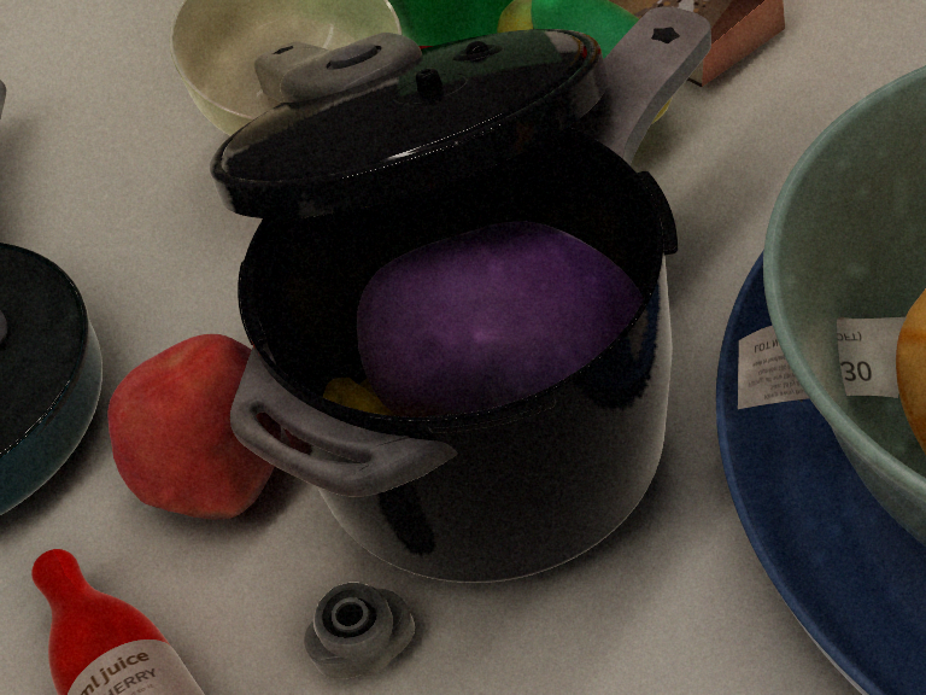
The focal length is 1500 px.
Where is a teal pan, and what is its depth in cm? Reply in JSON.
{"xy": [53, 453], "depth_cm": 46.4}
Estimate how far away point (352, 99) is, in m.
0.443
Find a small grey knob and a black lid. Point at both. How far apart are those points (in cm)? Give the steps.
Small grey knob: at (359, 613), depth ≈ 41.4 cm
Black lid: at (449, 122), depth ≈ 40.4 cm
Gap in the image plane ≈ 13.6 cm
Depth gap = 41.4 − 40.4 = 1.0 cm
Distance = √(gap in the image plane² + depth gap²) = √(13.6² + 1.0²) = 13.6 cm
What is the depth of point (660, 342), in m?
0.395
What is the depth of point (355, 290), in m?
0.466
